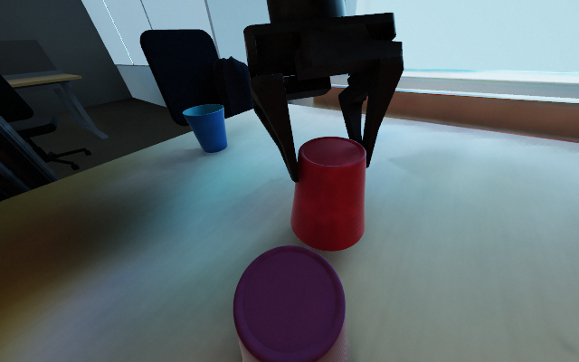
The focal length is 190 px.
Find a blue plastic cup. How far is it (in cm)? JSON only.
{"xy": [208, 133], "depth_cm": 36.7}
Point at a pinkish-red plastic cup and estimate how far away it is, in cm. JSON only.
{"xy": [324, 167], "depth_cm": 13.2}
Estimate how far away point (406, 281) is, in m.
0.171
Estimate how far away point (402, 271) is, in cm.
17.7
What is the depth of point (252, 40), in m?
0.113
